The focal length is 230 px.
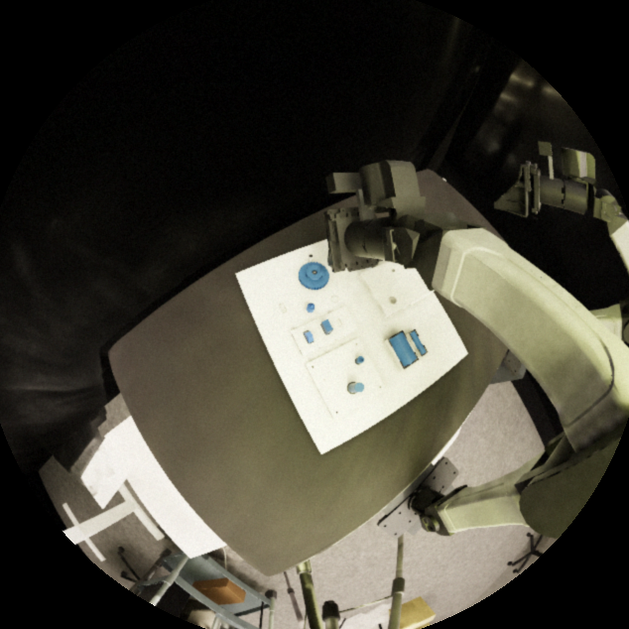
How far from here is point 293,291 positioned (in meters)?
0.444

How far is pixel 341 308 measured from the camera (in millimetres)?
432

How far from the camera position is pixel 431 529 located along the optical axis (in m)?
0.216

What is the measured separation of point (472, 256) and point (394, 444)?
372mm

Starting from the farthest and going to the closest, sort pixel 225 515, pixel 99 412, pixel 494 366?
pixel 99 412
pixel 494 366
pixel 225 515

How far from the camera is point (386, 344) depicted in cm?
41.9

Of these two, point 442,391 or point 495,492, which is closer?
point 495,492

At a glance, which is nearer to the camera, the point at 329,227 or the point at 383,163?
the point at 383,163

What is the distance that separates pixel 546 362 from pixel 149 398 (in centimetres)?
55.1

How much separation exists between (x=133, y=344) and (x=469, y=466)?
6.228 feet

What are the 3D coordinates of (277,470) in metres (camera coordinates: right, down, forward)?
(-0.065, 0.273, 0.331)

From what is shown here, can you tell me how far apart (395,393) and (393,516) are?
0.263m

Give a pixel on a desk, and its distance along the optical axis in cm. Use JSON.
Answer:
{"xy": [130, 498], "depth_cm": 76.1}

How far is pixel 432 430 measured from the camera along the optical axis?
1.240 feet

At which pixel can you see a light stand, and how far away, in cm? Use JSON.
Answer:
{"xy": [301, 570], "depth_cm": 24.9}

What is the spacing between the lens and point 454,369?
1.400ft

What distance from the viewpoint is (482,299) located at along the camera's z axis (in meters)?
0.134

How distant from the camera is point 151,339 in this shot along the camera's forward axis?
385 mm

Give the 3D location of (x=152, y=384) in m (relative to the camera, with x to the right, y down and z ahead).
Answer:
(-0.319, 0.137, 0.355)
